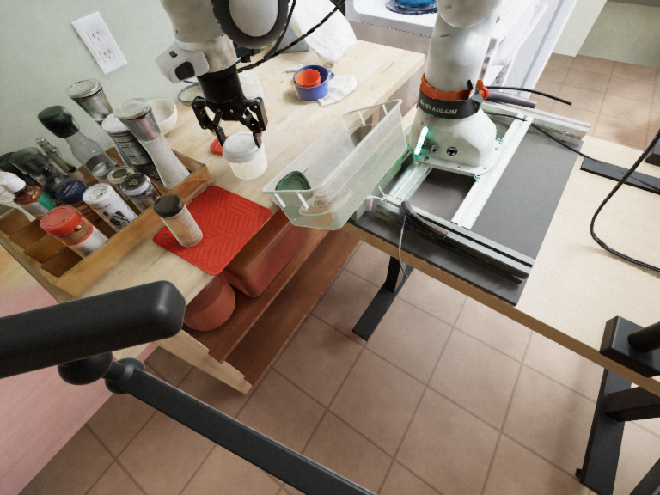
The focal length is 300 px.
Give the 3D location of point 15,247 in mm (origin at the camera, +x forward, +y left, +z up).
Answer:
(579, 602, -1)

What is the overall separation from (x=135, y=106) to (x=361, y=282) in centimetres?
120.8

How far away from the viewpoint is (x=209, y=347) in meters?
0.904

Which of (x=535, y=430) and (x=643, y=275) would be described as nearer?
(x=643, y=275)

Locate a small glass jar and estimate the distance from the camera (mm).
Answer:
(138, 200), 610 mm

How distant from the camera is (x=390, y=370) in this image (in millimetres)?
1305

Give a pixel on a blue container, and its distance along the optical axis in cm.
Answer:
[309,94], 87.4 cm

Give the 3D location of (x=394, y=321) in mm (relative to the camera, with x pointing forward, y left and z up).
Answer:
(1427, -306, -351)

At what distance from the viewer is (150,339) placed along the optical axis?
186 millimetres

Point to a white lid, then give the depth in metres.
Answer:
(237,143), 0.673 metres

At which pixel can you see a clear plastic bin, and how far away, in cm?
(339, 181), 57.5 cm

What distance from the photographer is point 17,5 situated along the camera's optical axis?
595 millimetres

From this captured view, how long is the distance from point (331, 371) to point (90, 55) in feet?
4.264

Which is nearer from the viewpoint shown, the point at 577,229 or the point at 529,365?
the point at 577,229

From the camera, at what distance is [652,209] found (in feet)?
2.178

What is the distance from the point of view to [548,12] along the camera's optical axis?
1.634m

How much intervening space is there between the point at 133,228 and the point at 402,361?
114.6 centimetres

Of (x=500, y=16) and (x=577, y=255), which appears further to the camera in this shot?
(x=500, y=16)

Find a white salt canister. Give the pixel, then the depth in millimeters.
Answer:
(118, 210), 576 millimeters

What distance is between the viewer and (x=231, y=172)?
74.2 centimetres

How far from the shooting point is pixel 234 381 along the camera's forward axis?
113.4cm

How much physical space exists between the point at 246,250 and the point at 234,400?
756mm

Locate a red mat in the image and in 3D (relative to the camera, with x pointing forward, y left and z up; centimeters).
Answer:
(229, 234), at (62.7, 21.0, 2.8)
